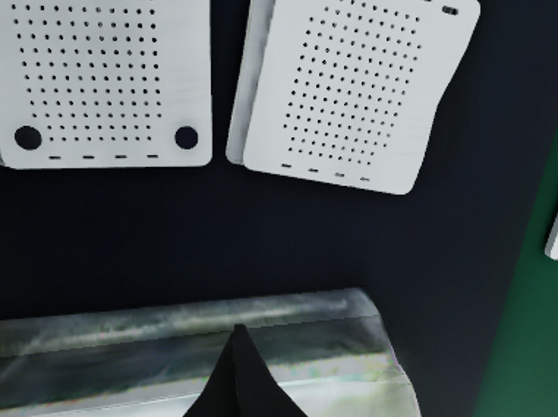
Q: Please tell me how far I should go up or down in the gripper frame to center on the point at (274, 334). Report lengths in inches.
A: Go 3.1 inches down.
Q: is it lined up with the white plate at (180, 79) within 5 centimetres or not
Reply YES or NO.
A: NO
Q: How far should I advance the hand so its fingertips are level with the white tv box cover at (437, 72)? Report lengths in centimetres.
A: Something like 11.1 centimetres.
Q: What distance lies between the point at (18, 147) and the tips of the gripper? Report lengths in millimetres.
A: Around 144 millimetres to the point at (18, 147).
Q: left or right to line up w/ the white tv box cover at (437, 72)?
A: Right, as far as I can tell.
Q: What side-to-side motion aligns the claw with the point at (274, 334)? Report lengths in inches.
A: Estimate: 0.8 inches to the right.
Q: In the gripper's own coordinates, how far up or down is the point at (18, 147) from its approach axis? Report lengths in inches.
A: It's 1.5 inches up in the gripper's frame.
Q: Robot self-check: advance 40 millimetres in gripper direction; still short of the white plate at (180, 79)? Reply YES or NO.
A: YES
